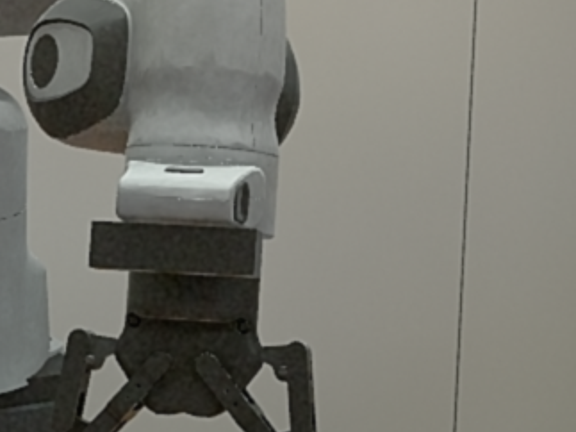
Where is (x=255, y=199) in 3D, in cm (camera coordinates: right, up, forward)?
(-1.8, 0.9, 123.8)

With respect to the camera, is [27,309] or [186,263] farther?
[27,309]

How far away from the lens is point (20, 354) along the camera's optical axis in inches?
71.24

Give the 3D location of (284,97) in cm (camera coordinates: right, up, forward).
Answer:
(-0.2, 7.3, 137.1)

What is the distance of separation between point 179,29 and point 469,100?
5.075 ft

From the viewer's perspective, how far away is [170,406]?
4.123 feet

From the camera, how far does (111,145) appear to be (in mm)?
1325

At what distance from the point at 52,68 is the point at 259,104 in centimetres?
13.3

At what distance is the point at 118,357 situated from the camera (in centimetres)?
126.4

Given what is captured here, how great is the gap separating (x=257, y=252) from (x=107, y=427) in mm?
143

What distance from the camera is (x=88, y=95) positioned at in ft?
4.192

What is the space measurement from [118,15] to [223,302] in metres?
0.179

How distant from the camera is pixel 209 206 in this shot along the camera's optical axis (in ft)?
3.892

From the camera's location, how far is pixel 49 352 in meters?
1.861

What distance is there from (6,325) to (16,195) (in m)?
0.105

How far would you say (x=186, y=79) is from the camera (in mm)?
1239

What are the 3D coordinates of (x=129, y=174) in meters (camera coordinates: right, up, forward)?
(-0.086, 0.023, 1.212)

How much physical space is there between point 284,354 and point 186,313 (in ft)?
0.210

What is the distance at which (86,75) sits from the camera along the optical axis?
4.190 ft
